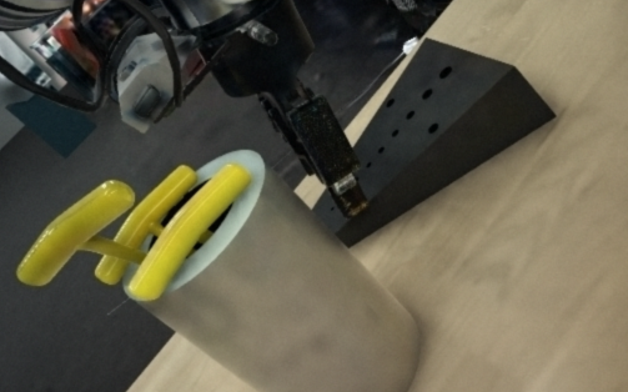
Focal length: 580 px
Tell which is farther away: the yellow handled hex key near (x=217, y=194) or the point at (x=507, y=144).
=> The point at (x=507, y=144).
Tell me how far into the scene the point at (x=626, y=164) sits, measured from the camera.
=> ~362 millimeters.
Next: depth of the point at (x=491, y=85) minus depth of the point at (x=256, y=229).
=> ~145 millimeters.
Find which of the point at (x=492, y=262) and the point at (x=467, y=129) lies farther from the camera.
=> The point at (x=467, y=129).
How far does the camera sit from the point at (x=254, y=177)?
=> ~296 millimeters.
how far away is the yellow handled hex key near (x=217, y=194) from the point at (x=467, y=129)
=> ~225 millimeters.
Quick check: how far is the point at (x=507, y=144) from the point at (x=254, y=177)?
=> ~223 millimeters.
